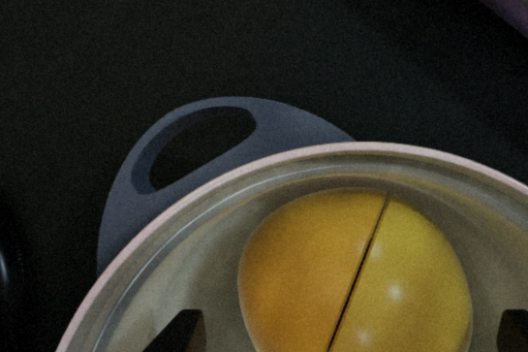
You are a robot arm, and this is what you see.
**Question:** How far is pixel column 46, row 182 from me, looking through this camera (centimeters)?
**Answer:** 13.6 centimetres

**Question:** For pixel column 46, row 182, what's the left/right correction for the gripper (centimeters)?
**Answer:** left: 9.0 centimetres

**Question:** What depth would a depth sensor at the camera report for pixel column 258, row 174 (centimeters)?
**Answer:** 8.6 centimetres

